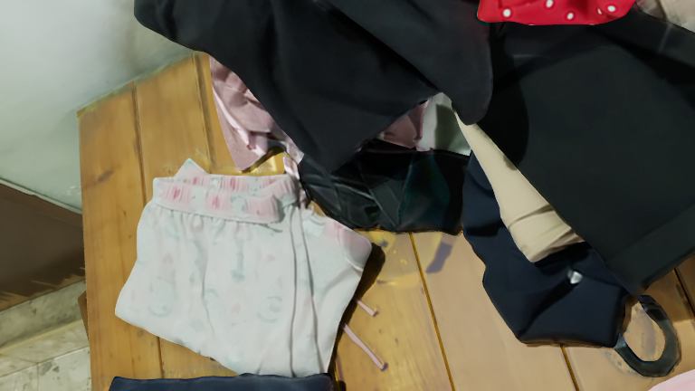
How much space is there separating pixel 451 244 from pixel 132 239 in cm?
37.9

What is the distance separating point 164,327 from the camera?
27.17 inches

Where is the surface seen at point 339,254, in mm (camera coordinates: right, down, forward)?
(-7, 55, 621)

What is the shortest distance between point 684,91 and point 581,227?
0.371 feet

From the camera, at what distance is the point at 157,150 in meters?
0.797

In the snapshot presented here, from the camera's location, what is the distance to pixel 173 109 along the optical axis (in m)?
0.808

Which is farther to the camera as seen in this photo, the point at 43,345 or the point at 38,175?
the point at 43,345

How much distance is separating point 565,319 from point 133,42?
1.905ft

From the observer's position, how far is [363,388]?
601 millimetres

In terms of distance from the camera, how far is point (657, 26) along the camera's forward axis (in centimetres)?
43.6

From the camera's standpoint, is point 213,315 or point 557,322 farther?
point 213,315

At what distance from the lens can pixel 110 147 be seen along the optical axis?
83.3cm

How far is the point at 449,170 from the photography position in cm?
59.2

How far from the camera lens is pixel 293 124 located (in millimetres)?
583

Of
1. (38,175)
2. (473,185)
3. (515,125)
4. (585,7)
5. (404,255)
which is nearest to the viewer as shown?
(585,7)

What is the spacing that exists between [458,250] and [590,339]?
0.449ft

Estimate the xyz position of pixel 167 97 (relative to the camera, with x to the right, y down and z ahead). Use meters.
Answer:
(-0.220, -0.120, 0.818)
